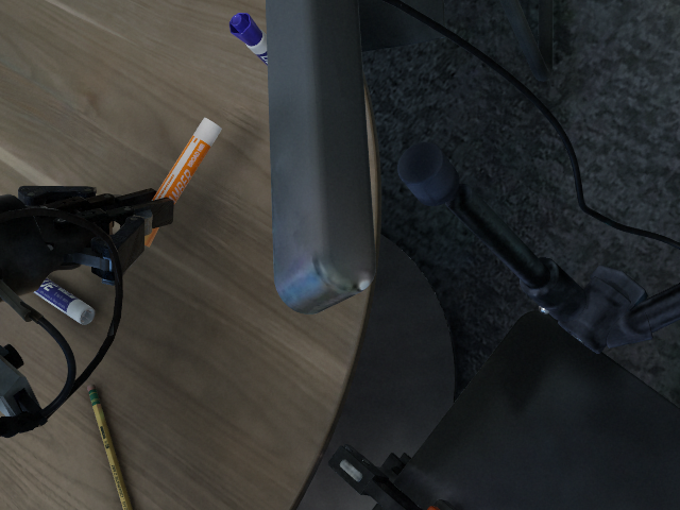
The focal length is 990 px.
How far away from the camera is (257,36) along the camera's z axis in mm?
772

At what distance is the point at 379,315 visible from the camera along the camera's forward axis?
1554 mm

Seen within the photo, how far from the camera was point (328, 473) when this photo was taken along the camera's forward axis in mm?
1510

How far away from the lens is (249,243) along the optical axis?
2.751 feet

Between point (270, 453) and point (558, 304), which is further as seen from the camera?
point (270, 453)

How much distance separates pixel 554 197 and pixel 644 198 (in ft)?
0.435

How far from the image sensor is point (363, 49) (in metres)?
1.206

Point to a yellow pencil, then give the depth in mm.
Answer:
(118, 472), 819 mm

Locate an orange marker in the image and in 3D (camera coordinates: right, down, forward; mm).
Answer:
(186, 162), at (-125, -76, 809)

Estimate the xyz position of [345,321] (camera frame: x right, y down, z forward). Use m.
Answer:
(0.005, 0.052, 0.780)

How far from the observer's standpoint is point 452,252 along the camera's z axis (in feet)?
5.082

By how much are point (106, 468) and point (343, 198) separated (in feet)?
1.670

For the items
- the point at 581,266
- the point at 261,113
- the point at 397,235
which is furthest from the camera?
the point at 397,235

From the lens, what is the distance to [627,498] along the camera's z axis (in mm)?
623

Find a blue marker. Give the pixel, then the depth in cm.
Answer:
[53,294], 88.7 cm

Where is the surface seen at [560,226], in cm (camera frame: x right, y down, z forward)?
(33.1, -4.2, 148.9)

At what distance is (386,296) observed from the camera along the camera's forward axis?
5.121 ft

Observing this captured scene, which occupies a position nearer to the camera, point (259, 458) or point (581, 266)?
point (259, 458)

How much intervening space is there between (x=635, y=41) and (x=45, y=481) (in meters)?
1.108

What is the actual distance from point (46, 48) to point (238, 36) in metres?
0.331
